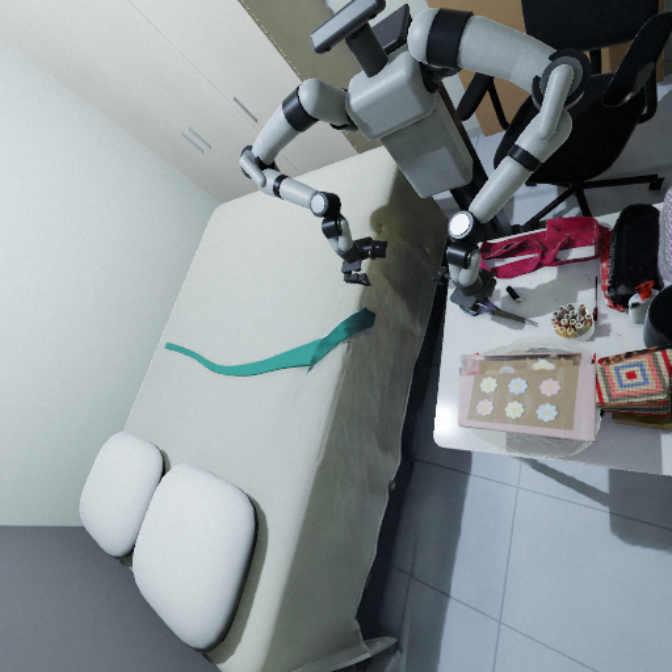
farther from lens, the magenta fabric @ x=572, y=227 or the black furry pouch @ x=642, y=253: The magenta fabric.
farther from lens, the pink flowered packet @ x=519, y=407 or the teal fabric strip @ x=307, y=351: The teal fabric strip.
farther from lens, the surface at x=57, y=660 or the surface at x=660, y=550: The surface at x=660, y=550.
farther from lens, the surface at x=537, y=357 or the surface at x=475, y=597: The surface at x=475, y=597.
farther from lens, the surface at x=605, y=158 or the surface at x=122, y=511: The surface at x=122, y=511.
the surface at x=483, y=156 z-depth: 218.1 cm.
